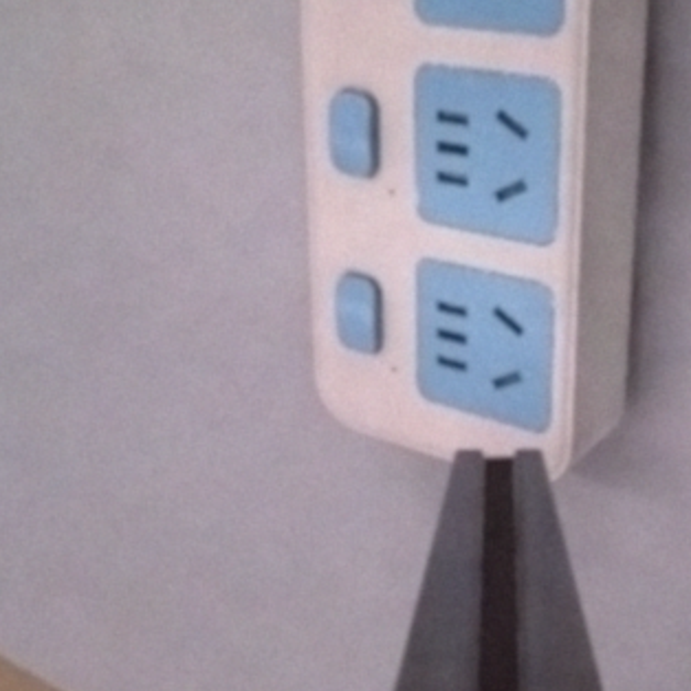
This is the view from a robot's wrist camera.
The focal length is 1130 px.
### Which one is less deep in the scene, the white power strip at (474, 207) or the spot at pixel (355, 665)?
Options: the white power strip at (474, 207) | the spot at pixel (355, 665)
the white power strip at (474, 207)

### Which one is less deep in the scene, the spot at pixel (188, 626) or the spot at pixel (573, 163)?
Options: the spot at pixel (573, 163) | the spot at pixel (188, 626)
the spot at pixel (573, 163)

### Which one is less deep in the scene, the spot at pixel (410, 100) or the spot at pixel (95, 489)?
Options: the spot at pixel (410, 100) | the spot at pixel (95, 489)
the spot at pixel (410, 100)

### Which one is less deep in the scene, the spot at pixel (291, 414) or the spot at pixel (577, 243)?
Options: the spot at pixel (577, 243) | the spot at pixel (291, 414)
the spot at pixel (577, 243)

